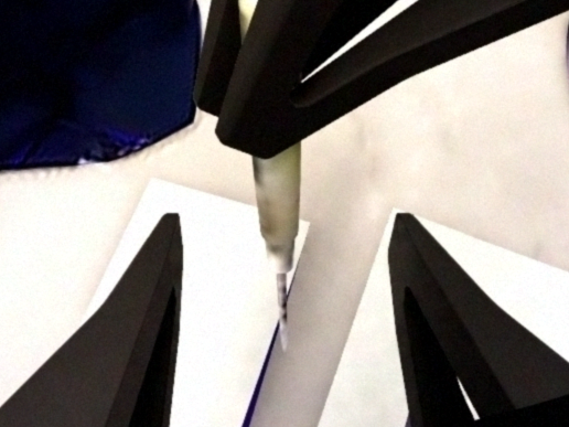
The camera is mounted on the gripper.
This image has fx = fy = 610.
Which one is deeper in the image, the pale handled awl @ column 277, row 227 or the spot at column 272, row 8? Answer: pale handled awl @ column 277, row 227
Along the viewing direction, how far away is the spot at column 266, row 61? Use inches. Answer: 4.1
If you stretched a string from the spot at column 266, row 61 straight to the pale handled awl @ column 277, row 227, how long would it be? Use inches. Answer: 2.2
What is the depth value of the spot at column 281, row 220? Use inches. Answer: 5.9
